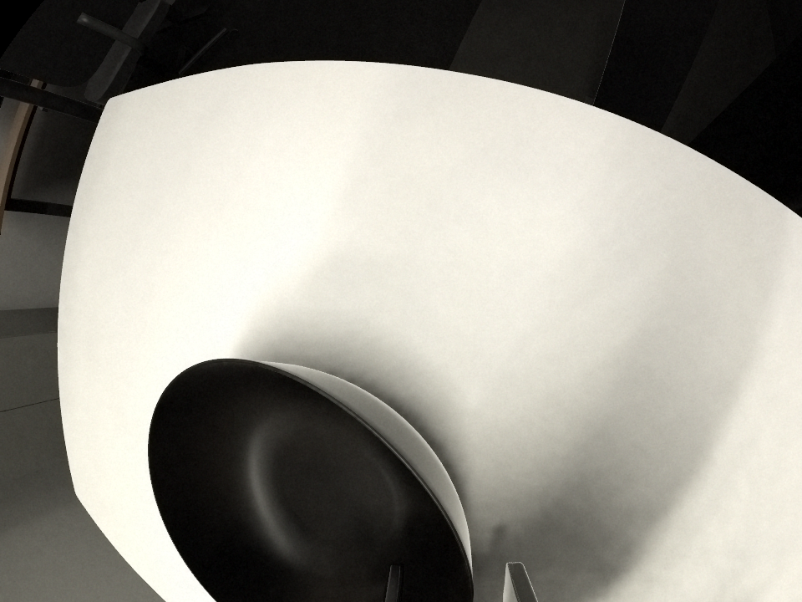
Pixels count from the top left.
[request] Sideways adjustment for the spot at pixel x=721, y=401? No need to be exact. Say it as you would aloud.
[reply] Right: five inches
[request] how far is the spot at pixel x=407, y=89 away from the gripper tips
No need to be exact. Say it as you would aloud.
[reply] Nine inches
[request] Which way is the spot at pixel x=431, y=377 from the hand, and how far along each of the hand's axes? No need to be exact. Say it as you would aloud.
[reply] Left: zero inches, up: three inches, forward: two inches
